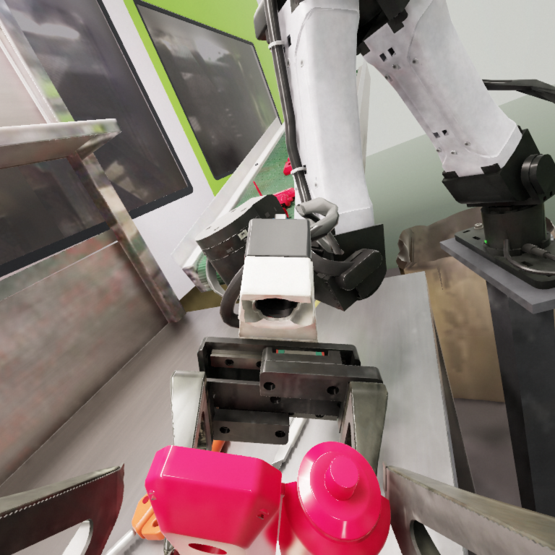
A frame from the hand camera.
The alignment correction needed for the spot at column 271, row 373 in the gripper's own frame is 0.9cm to the right and 2.4cm up.
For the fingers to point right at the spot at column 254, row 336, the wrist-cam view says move up.
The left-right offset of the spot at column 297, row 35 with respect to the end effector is 3.1cm to the right.
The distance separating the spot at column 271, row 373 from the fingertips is 6.4cm.
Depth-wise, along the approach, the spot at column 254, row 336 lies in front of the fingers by 8.0cm.
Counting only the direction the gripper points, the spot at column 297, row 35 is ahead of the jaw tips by 10.0cm.
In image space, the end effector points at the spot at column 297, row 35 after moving up.
